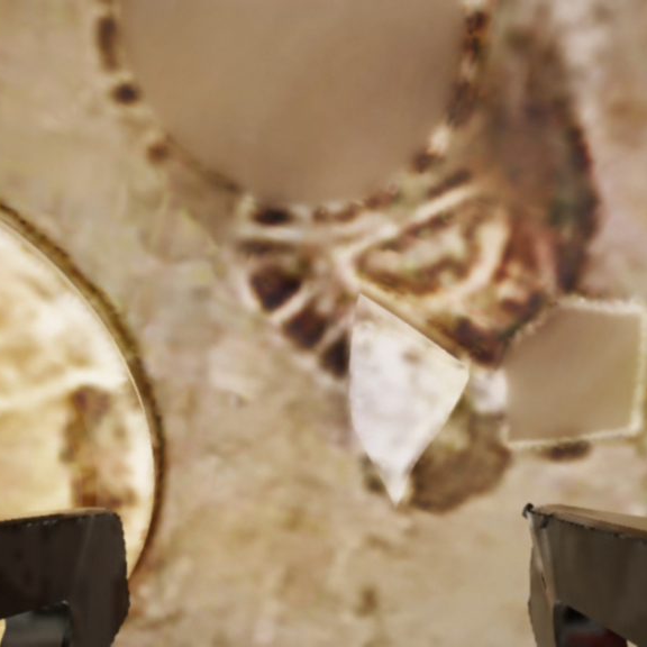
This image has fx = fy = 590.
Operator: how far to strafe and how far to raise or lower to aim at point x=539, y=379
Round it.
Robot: right: 2 in; up: 0 in
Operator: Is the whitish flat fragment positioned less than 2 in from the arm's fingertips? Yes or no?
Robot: no
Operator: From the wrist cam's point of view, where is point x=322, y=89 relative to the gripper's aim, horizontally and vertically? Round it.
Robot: left: 0 in; up: 3 in
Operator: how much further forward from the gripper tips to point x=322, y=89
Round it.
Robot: ~3 in
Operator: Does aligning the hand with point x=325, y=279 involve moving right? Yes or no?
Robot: no
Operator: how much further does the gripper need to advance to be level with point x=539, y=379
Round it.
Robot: ~3 in
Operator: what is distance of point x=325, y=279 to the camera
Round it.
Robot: ~6 in
